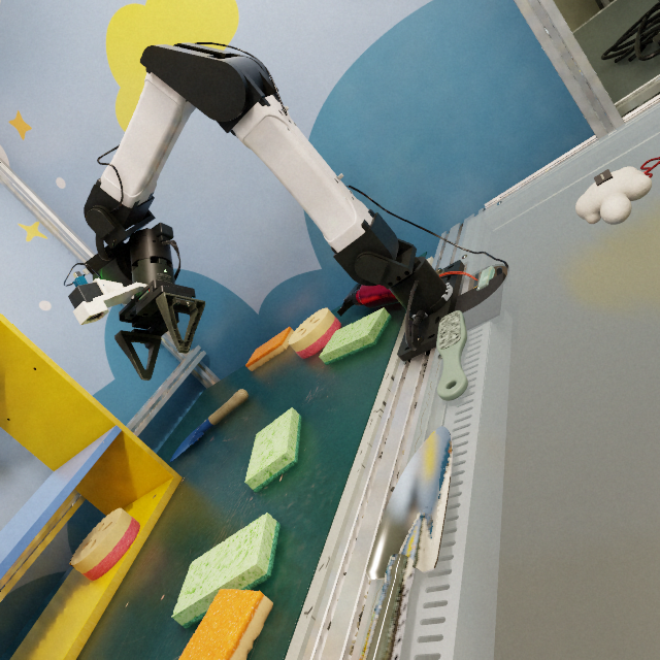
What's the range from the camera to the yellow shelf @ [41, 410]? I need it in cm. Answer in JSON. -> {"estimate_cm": 87}
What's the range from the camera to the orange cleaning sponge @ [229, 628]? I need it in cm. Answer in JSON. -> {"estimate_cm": 43}
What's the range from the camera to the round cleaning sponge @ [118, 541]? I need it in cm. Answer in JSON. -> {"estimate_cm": 75}
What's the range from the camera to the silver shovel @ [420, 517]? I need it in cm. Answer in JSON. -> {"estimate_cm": 39}
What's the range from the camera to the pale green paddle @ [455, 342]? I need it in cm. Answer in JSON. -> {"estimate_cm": 56}
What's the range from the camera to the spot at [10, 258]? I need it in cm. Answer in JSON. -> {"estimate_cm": 113}
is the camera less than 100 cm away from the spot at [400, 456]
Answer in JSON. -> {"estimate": true}
